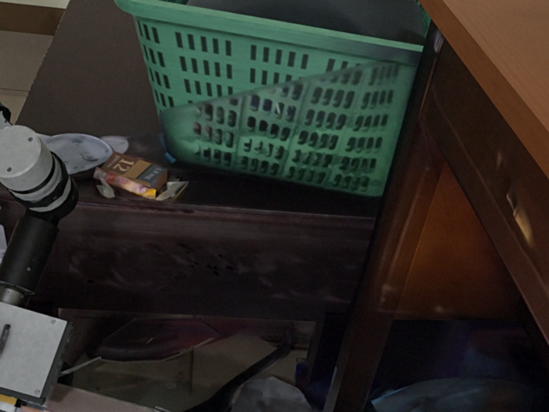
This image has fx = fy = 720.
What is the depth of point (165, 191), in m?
0.981
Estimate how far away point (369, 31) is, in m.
1.017
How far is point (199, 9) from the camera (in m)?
0.847
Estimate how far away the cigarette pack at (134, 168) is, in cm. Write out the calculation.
Physical size ≈ 8.6 cm
Endpoints: (109, 157), (165, 182)
Size in the image = √((165 − 109)² + (182 − 157)²) = 61 px
Depth = focal length × physical size / size in the image = 720 × 8.6 / 61 = 101.5 cm
